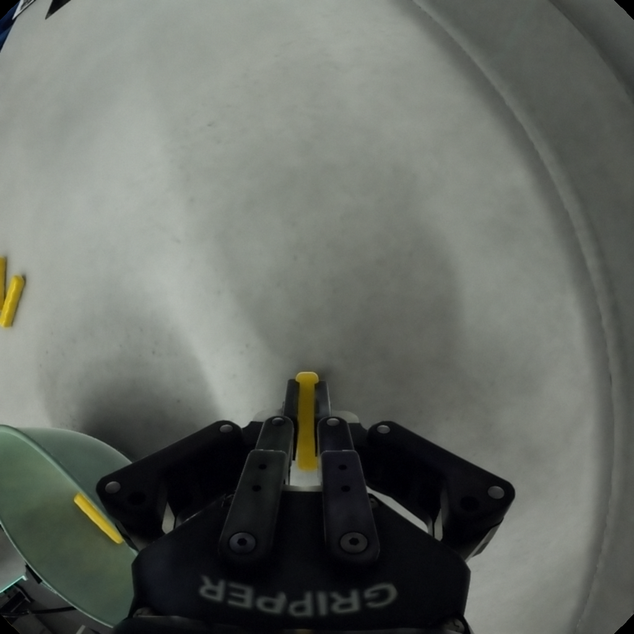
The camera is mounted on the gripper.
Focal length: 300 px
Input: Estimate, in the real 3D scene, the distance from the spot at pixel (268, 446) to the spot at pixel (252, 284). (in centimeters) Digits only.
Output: 10.5
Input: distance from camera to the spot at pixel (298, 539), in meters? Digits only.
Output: 0.059
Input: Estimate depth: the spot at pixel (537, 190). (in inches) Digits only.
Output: 6.7
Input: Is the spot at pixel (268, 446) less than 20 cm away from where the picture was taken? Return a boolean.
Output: true
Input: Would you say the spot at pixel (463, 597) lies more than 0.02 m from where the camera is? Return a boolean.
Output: true
